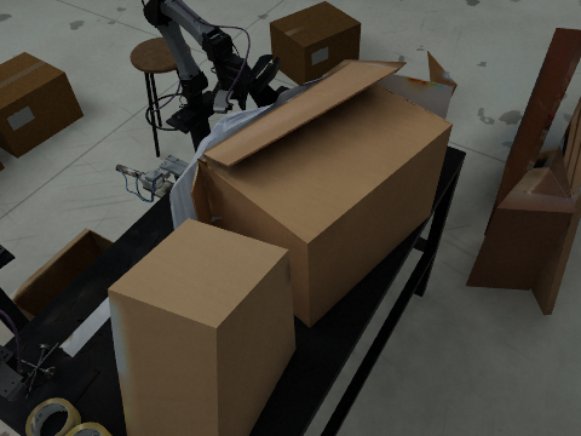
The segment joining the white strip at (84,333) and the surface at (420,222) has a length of 1.0 m.
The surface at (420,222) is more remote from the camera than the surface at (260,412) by 0.3 m.
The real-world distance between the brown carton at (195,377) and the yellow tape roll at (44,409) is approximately 0.5 m.
